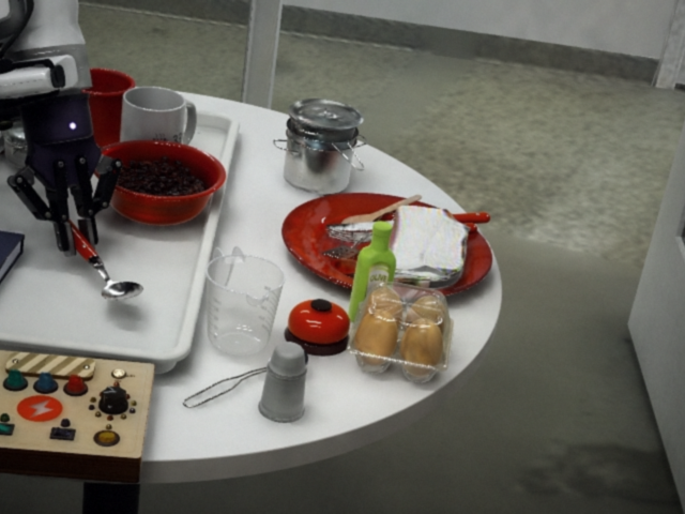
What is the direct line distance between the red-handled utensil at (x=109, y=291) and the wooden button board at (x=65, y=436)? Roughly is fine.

26 cm

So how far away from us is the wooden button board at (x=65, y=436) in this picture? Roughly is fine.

112 cm

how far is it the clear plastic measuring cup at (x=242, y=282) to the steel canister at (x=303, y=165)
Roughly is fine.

35 cm

